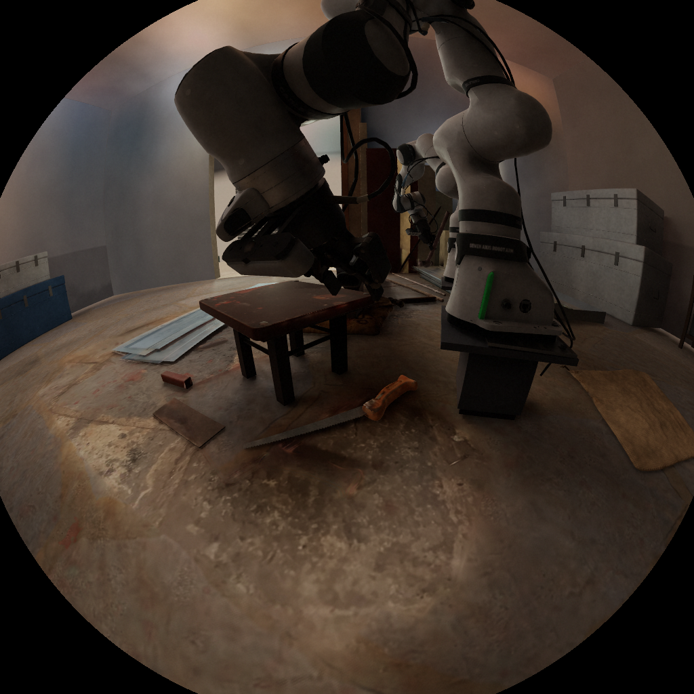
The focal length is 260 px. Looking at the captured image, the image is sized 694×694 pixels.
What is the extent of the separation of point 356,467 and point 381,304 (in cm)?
82.2

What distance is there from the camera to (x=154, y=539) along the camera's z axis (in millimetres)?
208

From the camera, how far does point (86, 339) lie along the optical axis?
936mm

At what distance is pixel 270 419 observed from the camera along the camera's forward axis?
1.529 feet

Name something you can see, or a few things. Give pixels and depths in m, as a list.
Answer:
- brown rectangular plate (171,413): 0.458 m
- brown burlap sack (615,398): 0.404 m
- dark red stool (260,318): 0.401 m

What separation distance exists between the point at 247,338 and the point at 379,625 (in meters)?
0.583

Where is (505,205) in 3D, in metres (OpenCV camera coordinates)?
(0.238, -0.213, 0.300)

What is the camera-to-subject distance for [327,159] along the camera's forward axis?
0.221 m

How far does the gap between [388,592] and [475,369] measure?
36.6 centimetres

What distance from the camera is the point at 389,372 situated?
2.057 ft

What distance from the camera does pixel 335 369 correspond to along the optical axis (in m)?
0.621

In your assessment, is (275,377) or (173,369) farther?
(173,369)

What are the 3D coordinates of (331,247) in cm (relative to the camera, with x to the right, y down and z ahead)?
(-1.8, -11.6, 28.9)

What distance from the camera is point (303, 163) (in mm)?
195

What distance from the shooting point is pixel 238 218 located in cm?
22.2

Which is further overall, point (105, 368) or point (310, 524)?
point (105, 368)

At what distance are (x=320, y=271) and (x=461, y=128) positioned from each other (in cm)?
34.0

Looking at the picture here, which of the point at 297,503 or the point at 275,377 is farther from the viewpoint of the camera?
the point at 275,377
